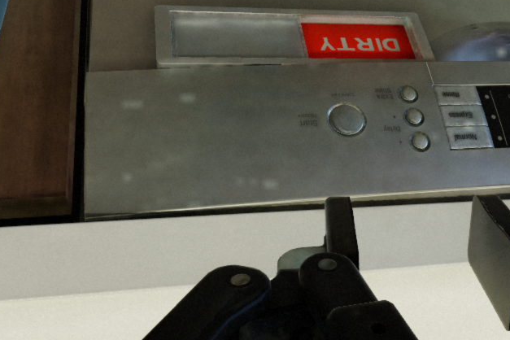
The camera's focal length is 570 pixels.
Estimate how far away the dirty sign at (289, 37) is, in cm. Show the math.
Actual span ~ 17.4 cm
Opposite edges: (155, 37), (426, 37)
Apparent span = 426 - 155 = 271 px
Depth = focal length * actual span / apparent span = 570 * 17.4 / 271 = 36.6 cm
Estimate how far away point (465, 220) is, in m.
0.320
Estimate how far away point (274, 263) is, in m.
0.285
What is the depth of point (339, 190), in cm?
31.4
